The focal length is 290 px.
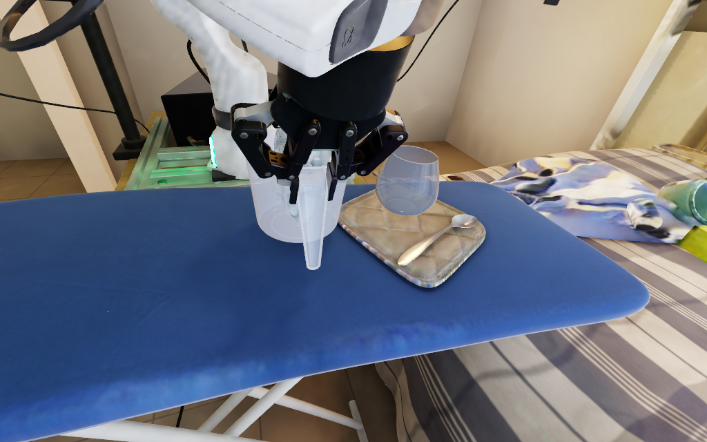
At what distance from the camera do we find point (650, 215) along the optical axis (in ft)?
2.56

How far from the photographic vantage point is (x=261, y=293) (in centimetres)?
32.4

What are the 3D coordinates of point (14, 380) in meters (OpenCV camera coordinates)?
(-0.263, 0.124, 0.228)

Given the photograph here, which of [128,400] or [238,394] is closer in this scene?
[128,400]

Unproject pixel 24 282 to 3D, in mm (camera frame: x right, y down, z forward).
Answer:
(-340, 64, 303)

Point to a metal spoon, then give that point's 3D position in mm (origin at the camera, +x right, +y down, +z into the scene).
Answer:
(405,256), at (69, 47, 388)

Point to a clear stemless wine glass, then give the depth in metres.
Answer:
(397,183), 0.429 metres

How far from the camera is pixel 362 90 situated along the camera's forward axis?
0.16m

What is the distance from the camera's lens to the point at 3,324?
0.26 meters

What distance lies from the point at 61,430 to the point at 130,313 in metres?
0.09

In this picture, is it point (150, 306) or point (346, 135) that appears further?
point (150, 306)

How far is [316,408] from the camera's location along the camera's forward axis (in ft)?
2.69

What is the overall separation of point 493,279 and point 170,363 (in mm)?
371

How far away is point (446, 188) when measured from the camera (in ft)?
1.98

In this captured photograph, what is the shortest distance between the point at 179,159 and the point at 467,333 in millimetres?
782

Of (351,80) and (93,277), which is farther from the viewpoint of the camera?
(93,277)

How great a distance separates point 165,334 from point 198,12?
50.1 cm

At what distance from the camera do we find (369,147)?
10.75 inches

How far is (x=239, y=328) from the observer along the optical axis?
0.29 m
